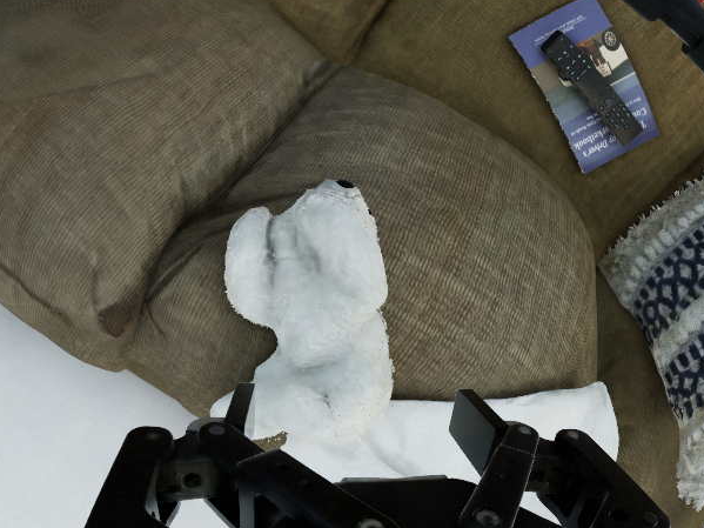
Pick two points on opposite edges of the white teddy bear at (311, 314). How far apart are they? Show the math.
Actual span ≈ 15.0 cm
Opposite edges: (292, 205), (334, 444)
Span in the image = √((334 - 292)² + (444 - 205)²) = 243 px
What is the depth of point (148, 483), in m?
0.08
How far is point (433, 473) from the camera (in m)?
0.30
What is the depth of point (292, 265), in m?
0.23
